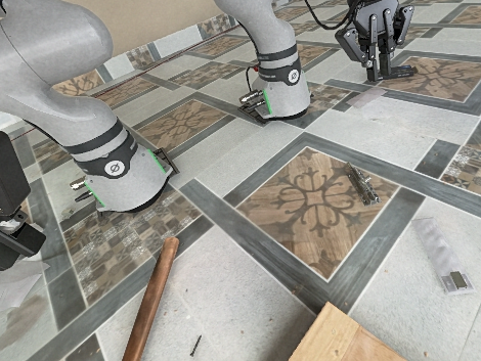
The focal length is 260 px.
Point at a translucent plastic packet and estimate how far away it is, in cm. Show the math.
Pixel: (429, 235)
Edge pixels: (431, 262), (453, 251)
Apparent span = sqrt((453 - 431)**2 + (262 - 251)**2) = 25 px
Actual span ~ 3.8 cm
Distance = focal length * actual span / apparent span = 260 * 3.8 / 25 = 39.5 cm
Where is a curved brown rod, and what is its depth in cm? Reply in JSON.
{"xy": [148, 314], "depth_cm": 41.6}
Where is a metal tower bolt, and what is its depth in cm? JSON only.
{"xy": [359, 179], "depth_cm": 54.8}
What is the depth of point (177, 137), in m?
0.853
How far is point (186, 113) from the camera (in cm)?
97.5
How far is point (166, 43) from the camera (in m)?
1.606
